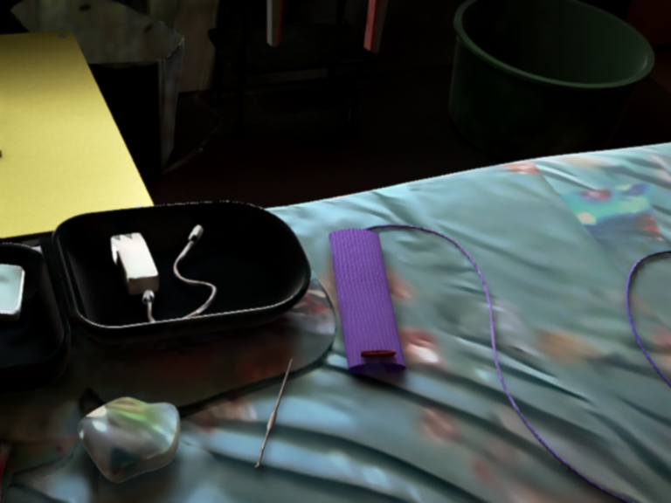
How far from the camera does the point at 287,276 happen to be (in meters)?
1.063

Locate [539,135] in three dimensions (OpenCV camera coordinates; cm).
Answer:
(39.1, -22.2, 195.8)

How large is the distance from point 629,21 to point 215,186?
119.9 cm

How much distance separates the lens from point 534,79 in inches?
73.56

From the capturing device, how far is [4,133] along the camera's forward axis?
1.375 meters

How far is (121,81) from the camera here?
1.709m

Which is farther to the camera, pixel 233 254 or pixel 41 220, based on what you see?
pixel 41 220

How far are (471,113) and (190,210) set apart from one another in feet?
3.414

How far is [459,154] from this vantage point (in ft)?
6.658

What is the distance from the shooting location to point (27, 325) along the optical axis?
962mm

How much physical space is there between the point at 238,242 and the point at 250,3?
812 mm

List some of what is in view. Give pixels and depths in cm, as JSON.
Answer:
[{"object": "thin rod", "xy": [273, 417], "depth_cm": 92.6}, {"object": "white adapter", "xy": [124, 253], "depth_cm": 103.1}, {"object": "small translucent packet", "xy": [118, 451], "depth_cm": 84.9}]

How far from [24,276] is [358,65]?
3.614 ft

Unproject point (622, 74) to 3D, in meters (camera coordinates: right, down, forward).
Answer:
(0.594, -0.366, 2.112)

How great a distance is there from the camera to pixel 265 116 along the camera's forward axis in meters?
2.043

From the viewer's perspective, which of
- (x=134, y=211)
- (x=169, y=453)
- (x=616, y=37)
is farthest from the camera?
(x=616, y=37)

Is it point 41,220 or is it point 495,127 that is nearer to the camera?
point 41,220

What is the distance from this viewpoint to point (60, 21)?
1.852 metres
